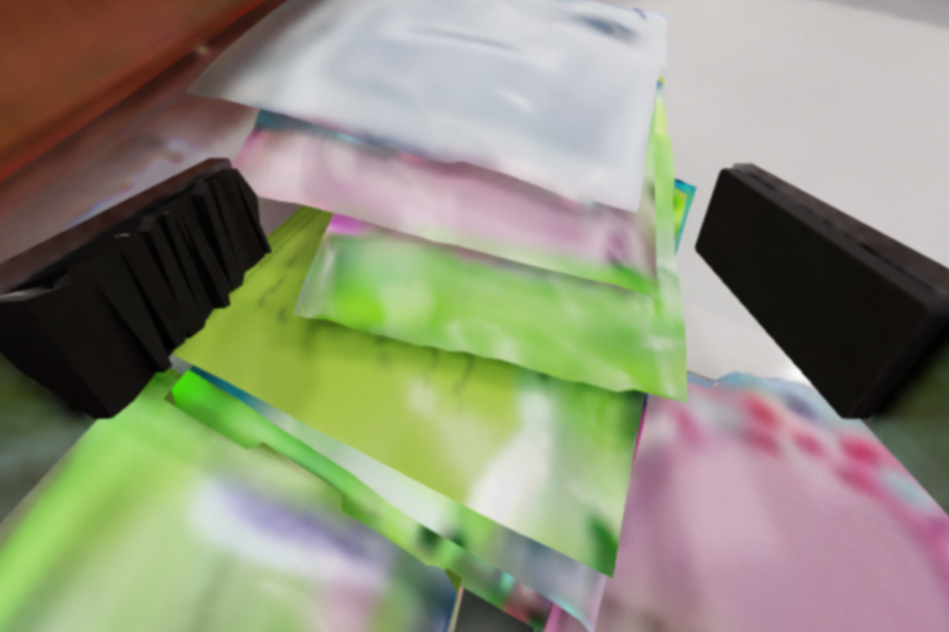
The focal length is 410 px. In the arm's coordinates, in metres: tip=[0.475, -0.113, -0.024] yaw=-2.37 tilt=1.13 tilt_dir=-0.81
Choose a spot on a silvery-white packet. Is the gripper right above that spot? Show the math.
Silvery-white packet: pixel (480, 60)
Spot straight below the gripper: (484, 221)
Error right in the image: about -0.001 m
Error up in the image: about 0.037 m
Image right, in the arm's axes = (cos(yaw), sin(yaw)) = (cos(-2.37), sin(-2.37)) = (-0.717, -0.697)
Image up, in the arm's axes = (-sin(yaw), cos(yaw)) = (0.697, -0.717)
Move = error right * image right + error up * image up = -0.001 * (-0.717, -0.697) + 0.037 * (0.697, -0.717) = (0.027, -0.026) m
New position = tip + move = (0.475, -0.113) + (0.027, -0.026) = (0.502, -0.139) m
Distance to move = sqrt(0.027^2 + (-0.026)^2) = 0.037 m
Lined up (within 0.02 m)? 0.037 >= 0.02, so no
